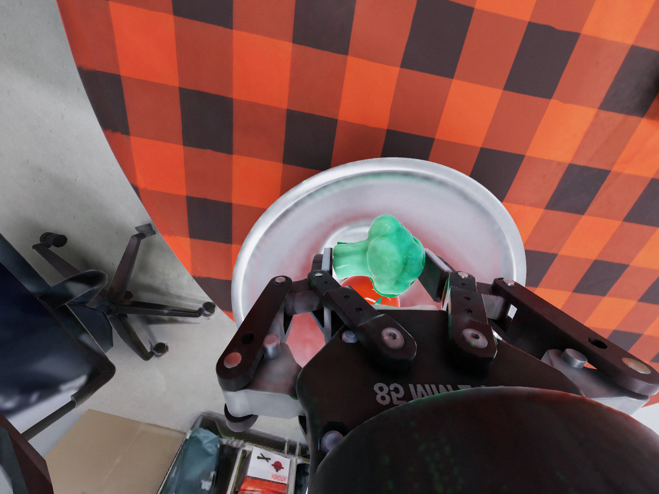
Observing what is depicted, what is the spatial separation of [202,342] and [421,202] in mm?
1436

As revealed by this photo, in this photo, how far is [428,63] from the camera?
161 mm

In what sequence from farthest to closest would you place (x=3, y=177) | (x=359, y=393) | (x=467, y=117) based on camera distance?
(x=3, y=177), (x=467, y=117), (x=359, y=393)

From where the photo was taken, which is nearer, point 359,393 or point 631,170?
point 359,393

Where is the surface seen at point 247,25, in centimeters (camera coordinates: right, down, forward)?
(-5.6, -15.3, 15.1)

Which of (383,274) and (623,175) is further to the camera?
(623,175)

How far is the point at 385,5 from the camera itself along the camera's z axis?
148mm

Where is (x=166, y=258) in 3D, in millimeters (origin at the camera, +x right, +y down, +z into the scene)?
(-762, 52, 1026)

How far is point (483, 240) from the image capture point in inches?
5.83

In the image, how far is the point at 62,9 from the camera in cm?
14.7

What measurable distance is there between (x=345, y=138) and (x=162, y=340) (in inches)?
60.03

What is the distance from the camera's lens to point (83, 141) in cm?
83.6

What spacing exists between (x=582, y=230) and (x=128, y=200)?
1.313 m

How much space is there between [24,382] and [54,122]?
0.925 meters

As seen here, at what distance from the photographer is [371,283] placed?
192 millimetres

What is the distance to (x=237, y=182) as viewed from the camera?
0.190 metres

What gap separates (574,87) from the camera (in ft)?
0.549

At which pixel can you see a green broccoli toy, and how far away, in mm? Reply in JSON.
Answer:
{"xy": [389, 272], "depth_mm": 129}
